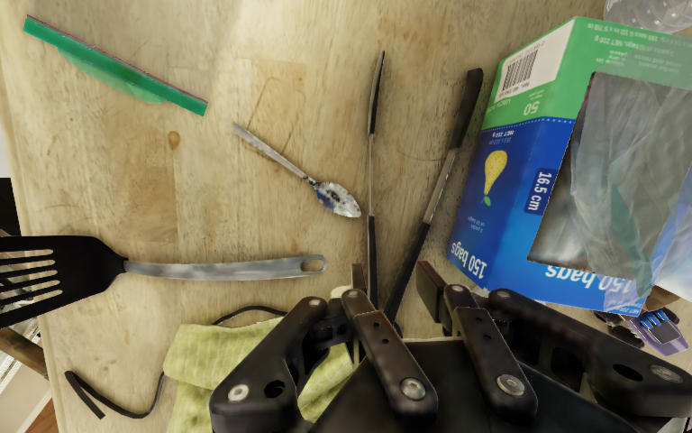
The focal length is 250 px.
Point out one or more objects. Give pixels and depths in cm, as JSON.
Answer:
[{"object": "blue box", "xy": [547, 79], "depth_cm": 17.1}, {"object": "slotted spatula", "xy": [83, 271], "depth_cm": 25.6}, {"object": "metal spoon", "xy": [334, 198], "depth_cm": 25.3}]

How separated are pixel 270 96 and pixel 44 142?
0.746 ft

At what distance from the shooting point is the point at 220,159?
24.6cm

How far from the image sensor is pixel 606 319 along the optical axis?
261mm

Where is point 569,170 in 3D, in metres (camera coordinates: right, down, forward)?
(0.159, -0.033, 0.175)

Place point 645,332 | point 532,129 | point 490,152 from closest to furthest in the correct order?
point 532,129
point 490,152
point 645,332

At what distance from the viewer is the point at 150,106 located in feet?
0.771

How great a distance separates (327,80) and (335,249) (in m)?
0.168

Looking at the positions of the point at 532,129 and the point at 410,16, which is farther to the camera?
the point at 410,16

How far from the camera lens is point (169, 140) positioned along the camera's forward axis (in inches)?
9.50

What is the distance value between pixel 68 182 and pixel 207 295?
0.177 meters

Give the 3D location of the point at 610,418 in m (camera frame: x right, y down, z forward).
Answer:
(0.066, 0.050, 0.061)

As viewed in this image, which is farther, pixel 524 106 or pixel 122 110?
pixel 122 110

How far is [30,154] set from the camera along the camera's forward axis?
0.795 feet

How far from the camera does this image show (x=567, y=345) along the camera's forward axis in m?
0.088

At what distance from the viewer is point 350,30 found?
224 mm

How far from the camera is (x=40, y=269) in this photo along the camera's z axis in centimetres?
23.6

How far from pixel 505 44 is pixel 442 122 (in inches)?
3.41
